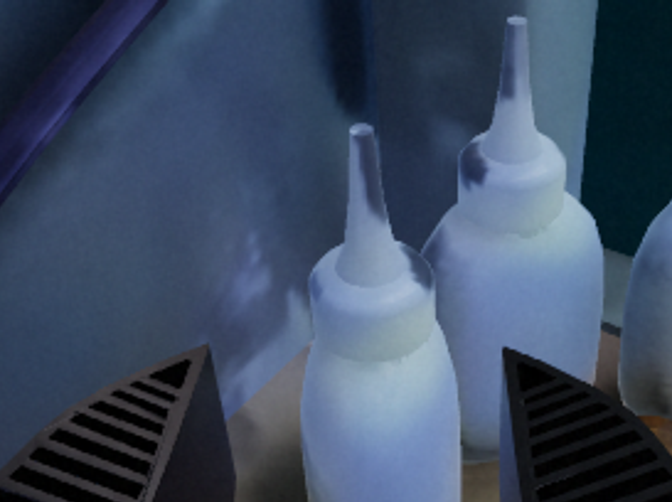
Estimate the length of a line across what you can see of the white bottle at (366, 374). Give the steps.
Actual span ≈ 2.7 cm
Edge pixels: (305, 374), (455, 374)
Apparent span = 455 - 305 = 150 px
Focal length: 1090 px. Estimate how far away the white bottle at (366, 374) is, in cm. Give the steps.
Depth = focal length · actual span / apparent span = 1090 · 2.7 / 150 = 19.6 cm
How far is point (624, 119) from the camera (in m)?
0.368
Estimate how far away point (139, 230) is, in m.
0.209
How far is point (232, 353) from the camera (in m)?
0.252
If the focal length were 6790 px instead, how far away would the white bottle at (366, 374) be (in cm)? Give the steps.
Depth = focal length · actual span / apparent span = 6790 · 2.7 / 150 = 122.2 cm
